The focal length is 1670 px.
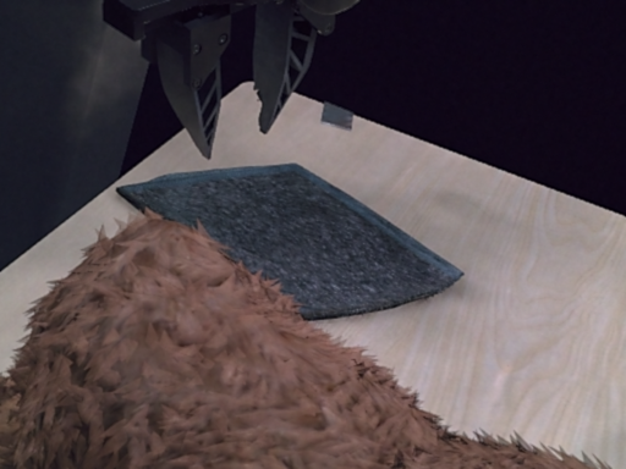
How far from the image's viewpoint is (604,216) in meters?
1.104

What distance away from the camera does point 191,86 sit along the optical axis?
2.469 ft

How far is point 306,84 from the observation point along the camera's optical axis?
2059mm

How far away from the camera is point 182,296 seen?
560 millimetres

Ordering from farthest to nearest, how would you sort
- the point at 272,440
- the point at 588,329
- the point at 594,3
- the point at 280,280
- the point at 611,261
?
the point at 594,3
the point at 611,261
the point at 588,329
the point at 280,280
the point at 272,440

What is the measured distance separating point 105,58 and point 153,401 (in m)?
0.465

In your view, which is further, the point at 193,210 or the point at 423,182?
the point at 423,182

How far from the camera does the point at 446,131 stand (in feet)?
6.668

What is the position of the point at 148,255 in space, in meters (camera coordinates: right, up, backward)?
(-0.056, -0.007, -0.569)

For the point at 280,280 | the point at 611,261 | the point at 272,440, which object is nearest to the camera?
the point at 272,440

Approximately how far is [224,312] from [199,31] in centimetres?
21.7

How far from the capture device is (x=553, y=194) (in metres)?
1.114

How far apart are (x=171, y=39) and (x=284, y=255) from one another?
0.173 metres

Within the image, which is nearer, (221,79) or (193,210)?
(193,210)

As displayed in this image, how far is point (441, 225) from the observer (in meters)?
1.006

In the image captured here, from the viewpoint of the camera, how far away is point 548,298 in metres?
0.951

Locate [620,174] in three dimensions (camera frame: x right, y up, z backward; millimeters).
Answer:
(365, 72, -1980)

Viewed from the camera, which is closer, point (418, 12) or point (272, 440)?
point (272, 440)

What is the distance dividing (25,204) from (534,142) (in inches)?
44.13

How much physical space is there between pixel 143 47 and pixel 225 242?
14.5 cm

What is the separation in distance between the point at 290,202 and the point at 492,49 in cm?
107.3

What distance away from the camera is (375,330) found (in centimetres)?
85.0

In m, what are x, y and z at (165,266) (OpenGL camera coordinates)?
(-0.050, -0.011, -0.566)
